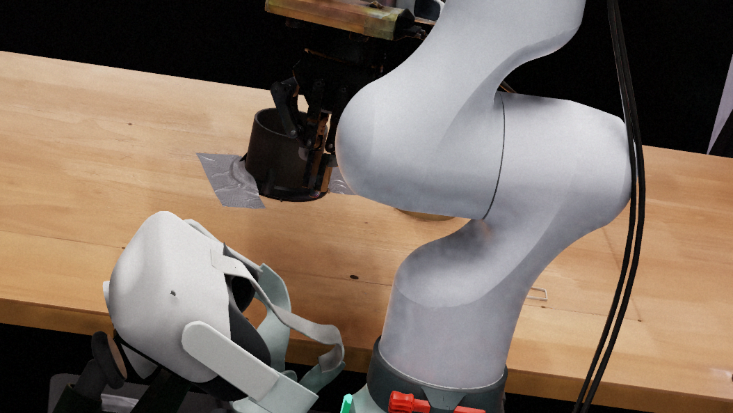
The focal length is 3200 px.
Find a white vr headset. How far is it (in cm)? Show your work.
Location: (170, 322)
Edges: (120, 256), (325, 385)
Size in pixels = sqrt((325 - 120)^2 + (385 - 256)^2) = 242 px
True size ≈ 22.5 cm
Depth = focal length * true size / size in pixels = 3200 * 22.5 / 242 = 297.5 cm
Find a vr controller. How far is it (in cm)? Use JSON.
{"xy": [105, 361], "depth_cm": 286.0}
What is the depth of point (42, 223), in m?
3.225
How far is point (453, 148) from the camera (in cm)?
261.9
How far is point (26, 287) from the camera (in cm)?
309.6
